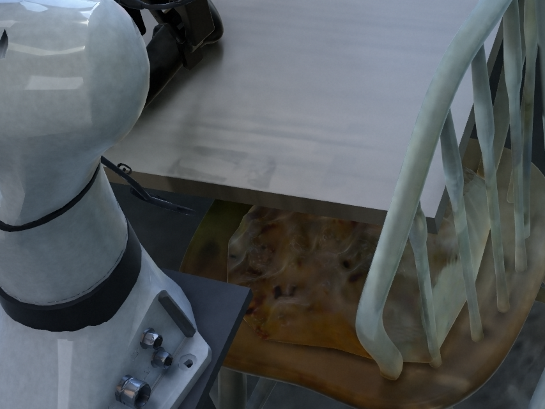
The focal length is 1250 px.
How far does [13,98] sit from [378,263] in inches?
14.95

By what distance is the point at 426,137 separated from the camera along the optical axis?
0.979 metres

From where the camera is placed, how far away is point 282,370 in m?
1.369

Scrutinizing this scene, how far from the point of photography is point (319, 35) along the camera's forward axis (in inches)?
49.83

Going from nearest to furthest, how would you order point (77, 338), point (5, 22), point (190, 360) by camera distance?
1. point (5, 22)
2. point (77, 338)
3. point (190, 360)

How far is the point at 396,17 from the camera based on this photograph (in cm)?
125.8

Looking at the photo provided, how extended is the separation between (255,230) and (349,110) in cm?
29.1

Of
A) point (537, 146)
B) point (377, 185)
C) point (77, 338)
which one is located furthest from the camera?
point (537, 146)

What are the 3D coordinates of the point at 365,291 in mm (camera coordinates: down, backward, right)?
(74, -1060, 79)

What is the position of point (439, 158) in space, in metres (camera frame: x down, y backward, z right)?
(-0.042, -1.138, 0.152)

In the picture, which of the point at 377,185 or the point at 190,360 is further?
the point at 377,185

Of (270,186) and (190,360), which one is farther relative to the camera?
(270,186)

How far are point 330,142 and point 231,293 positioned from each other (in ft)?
0.611

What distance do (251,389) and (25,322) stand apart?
96.3cm

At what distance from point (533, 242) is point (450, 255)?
160 millimetres

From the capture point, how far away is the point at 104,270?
0.944 meters

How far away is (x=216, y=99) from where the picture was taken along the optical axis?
4.074 feet

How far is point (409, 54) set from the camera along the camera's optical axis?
1.225 meters

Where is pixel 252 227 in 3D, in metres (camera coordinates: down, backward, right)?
(0.027, -1.448, -0.023)

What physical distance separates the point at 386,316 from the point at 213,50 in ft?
1.061

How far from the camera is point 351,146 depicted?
1.169 meters

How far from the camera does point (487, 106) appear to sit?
107.8cm

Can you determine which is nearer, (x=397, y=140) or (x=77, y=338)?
(x=77, y=338)
